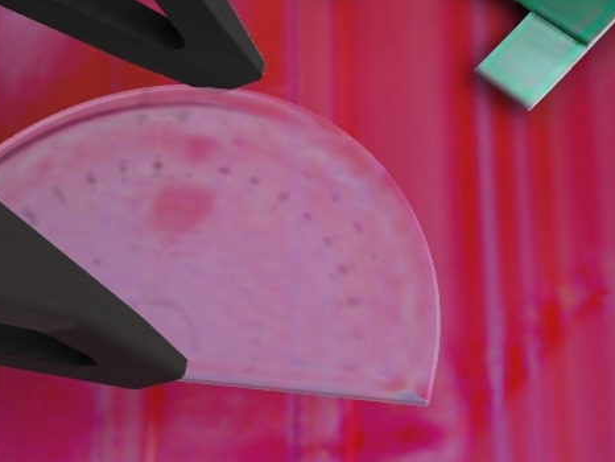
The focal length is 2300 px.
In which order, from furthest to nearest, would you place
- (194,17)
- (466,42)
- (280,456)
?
(466,42) > (280,456) > (194,17)

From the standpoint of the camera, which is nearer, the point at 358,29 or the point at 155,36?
the point at 155,36

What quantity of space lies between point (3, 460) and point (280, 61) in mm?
101

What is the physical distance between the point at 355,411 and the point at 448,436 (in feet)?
0.062

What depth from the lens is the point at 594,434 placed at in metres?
0.429

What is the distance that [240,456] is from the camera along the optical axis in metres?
0.441

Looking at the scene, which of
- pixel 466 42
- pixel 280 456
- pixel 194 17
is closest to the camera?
pixel 194 17

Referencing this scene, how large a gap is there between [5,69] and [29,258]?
0.497 ft

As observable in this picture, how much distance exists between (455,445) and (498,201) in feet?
0.171

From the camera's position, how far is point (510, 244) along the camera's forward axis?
45.1 cm

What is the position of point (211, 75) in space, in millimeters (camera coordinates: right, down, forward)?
(-17, -28, 419)

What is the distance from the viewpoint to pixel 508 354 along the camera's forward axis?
17.32 inches

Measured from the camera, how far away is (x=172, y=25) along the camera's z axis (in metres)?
0.415

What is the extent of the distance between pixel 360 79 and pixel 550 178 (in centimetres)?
4.7

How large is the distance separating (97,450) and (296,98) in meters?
0.085

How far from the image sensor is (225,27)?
403mm

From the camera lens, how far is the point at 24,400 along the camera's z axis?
456mm

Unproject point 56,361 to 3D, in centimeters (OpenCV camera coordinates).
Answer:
(-4.2, 2.2, 38.5)

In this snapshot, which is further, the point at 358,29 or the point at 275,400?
the point at 358,29

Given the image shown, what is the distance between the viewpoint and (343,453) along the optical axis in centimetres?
43.7

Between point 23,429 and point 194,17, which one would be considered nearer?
point 194,17

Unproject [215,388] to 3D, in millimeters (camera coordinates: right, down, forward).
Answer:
(-18, 31, 449)

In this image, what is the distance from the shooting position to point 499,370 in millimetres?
439
